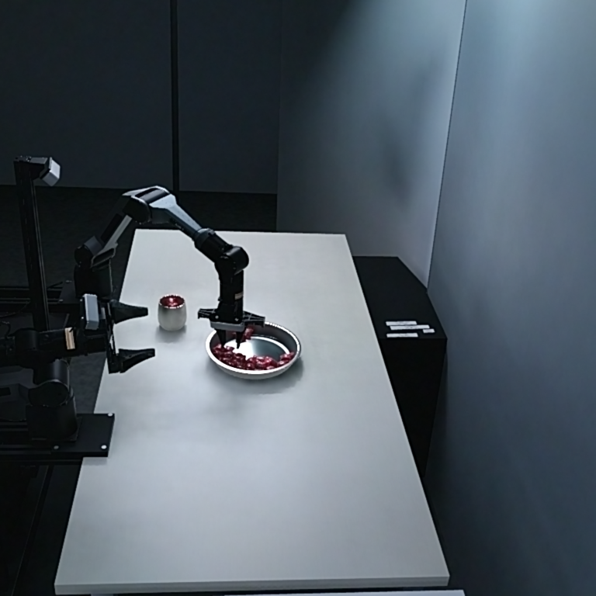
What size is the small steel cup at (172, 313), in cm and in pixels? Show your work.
Real size ~ 9.5 cm
Endpoints: (172, 294), (172, 330)
Apparent size = 330 - 294 = 36 px
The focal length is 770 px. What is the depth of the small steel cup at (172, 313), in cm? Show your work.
Distance = focal length * real size / apparent size = 770 * 9.5 / 36 = 203.2 cm
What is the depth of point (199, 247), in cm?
179.8
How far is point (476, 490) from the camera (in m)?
2.113
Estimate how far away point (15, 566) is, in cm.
194.0
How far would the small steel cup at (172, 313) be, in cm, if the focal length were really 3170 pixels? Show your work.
Distance = focal length * real size / apparent size = 3170 * 9.5 / 36 = 836.5 cm
